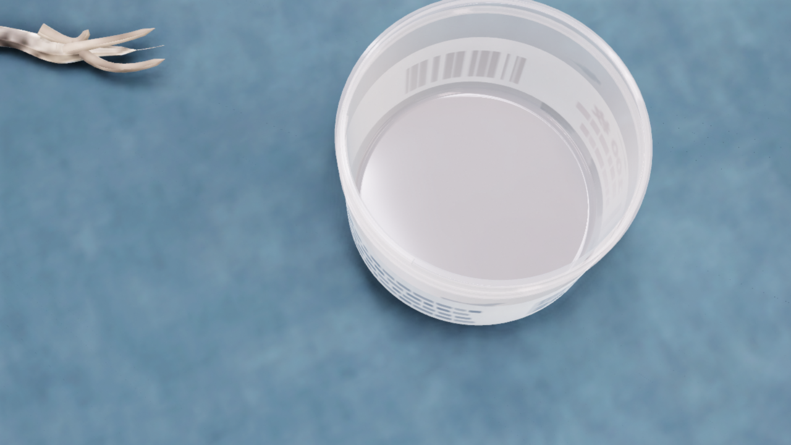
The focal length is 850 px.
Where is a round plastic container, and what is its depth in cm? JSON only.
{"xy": [463, 203], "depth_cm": 18.6}
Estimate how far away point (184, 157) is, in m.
0.190
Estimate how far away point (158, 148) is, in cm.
19.1
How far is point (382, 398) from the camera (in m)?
0.176
